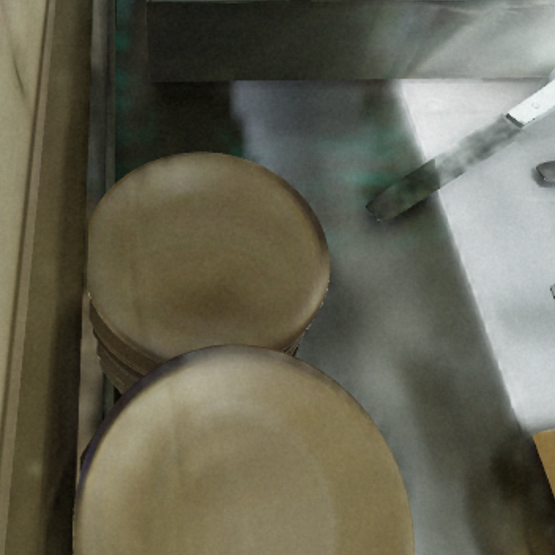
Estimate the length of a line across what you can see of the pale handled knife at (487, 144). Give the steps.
True span ≈ 2.8 cm
Edge pixels: (477, 129), (494, 154)
Apparent span = √((494 - 477)² + (154 - 129)²) = 30 px
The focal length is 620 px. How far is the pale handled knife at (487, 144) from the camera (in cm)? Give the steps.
Depth = focal length · true span / apparent span = 620 · 2.8 / 30 = 57.9 cm
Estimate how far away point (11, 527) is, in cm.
25.1
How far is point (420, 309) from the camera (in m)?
0.46
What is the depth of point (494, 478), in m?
0.40
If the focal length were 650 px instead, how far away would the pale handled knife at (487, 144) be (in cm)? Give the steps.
Depth = focal length · true span / apparent span = 650 · 2.8 / 30 = 60.7 cm
